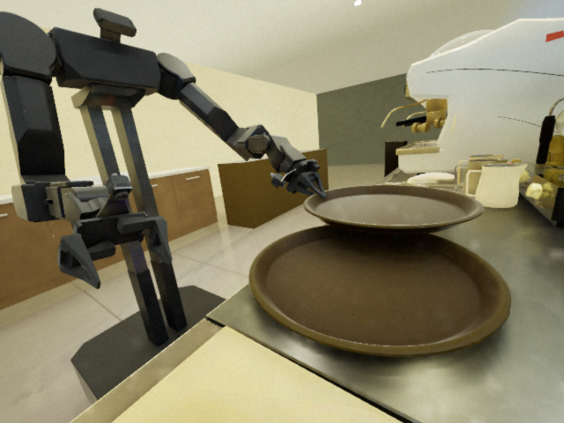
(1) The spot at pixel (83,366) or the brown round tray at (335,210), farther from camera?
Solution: the spot at pixel (83,366)
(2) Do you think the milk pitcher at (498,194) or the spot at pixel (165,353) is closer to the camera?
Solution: the spot at pixel (165,353)
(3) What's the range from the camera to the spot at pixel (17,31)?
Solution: 52.5 centimetres
